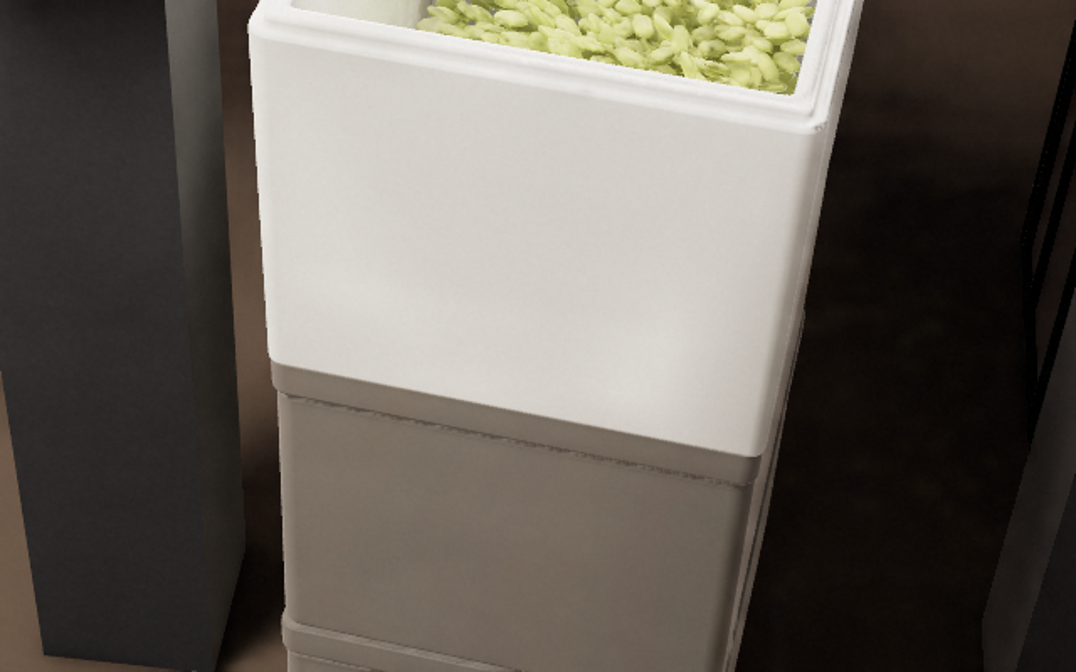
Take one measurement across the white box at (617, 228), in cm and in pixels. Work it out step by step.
True span ≈ 32.2 cm
Opposite edges: (261, 228), (813, 228)
Apparent span = 813 - 261 = 552 px
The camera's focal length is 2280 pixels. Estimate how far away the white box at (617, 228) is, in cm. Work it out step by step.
Depth = focal length * true span / apparent span = 2280 * 32.2 / 552 = 133.0 cm
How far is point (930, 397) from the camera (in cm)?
214.2
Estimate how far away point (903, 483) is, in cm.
205.8
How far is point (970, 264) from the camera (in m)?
2.29
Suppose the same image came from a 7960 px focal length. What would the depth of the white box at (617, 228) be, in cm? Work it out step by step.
Depth = focal length * true span / apparent span = 7960 * 32.2 / 552 = 464.3 cm
